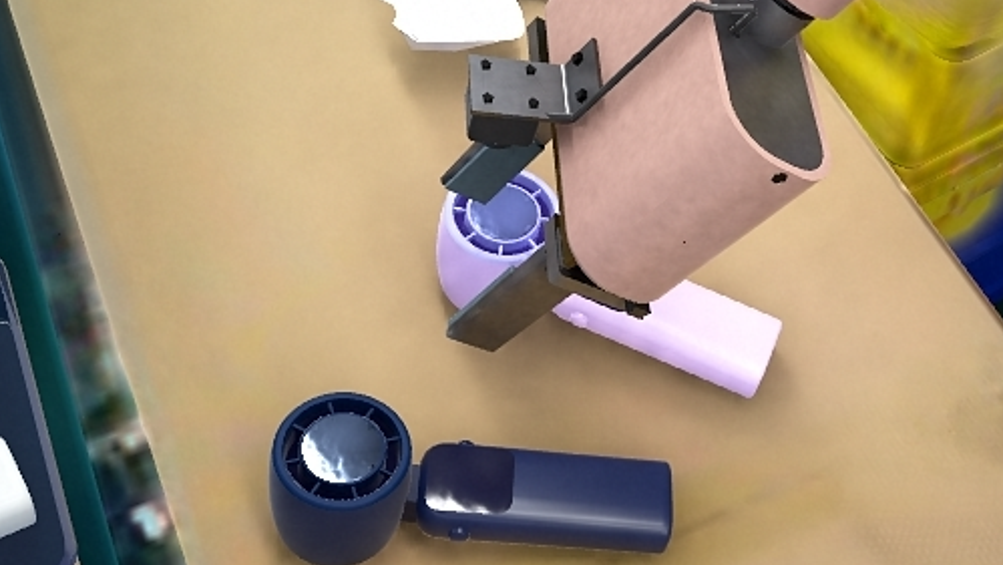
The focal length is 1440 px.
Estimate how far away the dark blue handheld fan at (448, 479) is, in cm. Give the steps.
True size ≈ 16.1 cm
Endpoints: (269, 479), (670, 479)
Size in the image = 670 − 269 = 401 px
Depth = focal length × true size / size in the image = 1440 × 16.1 / 401 = 57.8 cm
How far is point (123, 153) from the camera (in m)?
0.715
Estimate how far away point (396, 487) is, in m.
0.558
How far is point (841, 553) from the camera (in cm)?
61.7
